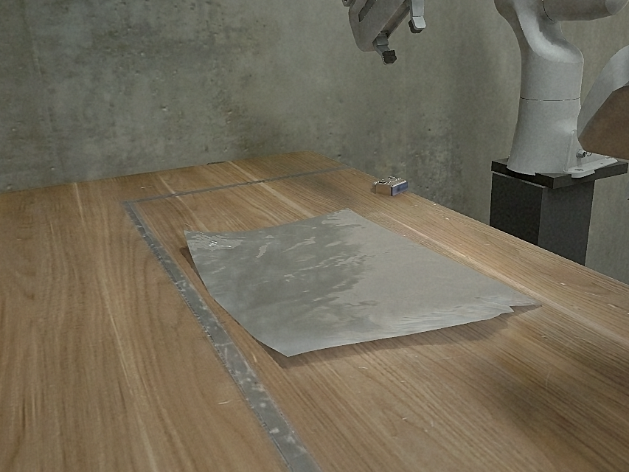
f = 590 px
Which is closer to the camera if you compare the shiny silver sheet located at (343, 272) and the surface at (310, 382)?
=> the surface at (310, 382)
Work out how far the surface at (543, 376) is from the camera's viewpoint. A rough figure will do. Write numbers in words.
=> fifty-three centimetres
Is distance camera to the surface at (624, 456) smaller than 76 centimetres? Yes or no?
=> yes
Do you think the surface at (402, 231) or the surface at (446, 344) is closer to the camera?
=> the surface at (446, 344)
Guess how far the surface at (299, 125) is from the lens. A rough figure will do. Write numbers in words.
=> one hundred forty-seven centimetres
Depth reading at the surface at (619, 404)? A rough figure will do. Write numbers in words.
=> forty-eight centimetres
What's the spatial distance between the surface at (299, 125) and the shiny silver sheet located at (343, 272)? A rough figure will do. Write numbers in words.
=> seventy-eight centimetres
